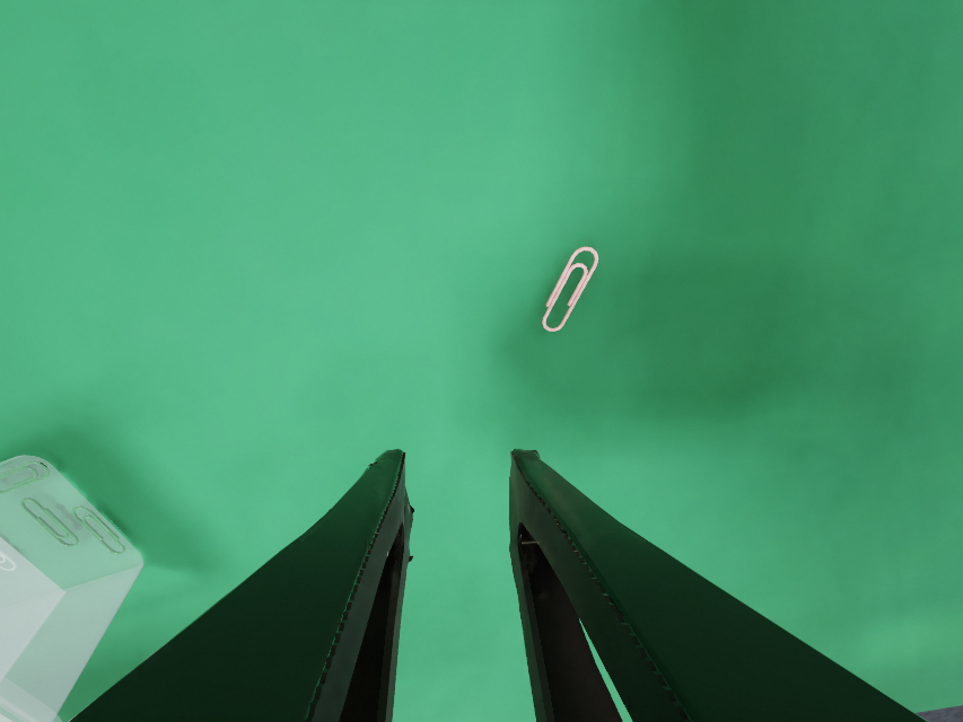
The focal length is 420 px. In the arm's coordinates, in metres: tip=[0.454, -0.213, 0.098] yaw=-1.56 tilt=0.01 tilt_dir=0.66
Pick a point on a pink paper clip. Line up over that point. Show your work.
Pink paper clip: pixel (551, 301)
Where the gripper would land: (450, 350)
Error right in the picture ~ 0.031 m
Error up in the picture ~ 0.018 m
Picture right, in the arm's axes = (cos(yaw), sin(yaw)) = (cos(-1.56), sin(-1.56)) = (0.011, -1.000)
Picture up, in the arm's axes = (-sin(yaw), cos(yaw)) = (1.000, 0.011)
Move = error right * picture right + error up * picture up = 0.031 * (0.011, -1.000) + 0.018 * (1.000, 0.011) = (0.018, -0.031) m
New position = tip + move = (0.454, -0.213) + (0.018, -0.031) = (0.472, -0.244) m
Length of the move = sqrt(0.018**2 + (-0.031)**2) = 0.036 m
Lined up already (within 0.02 m)? 0.036 >= 0.02, so no
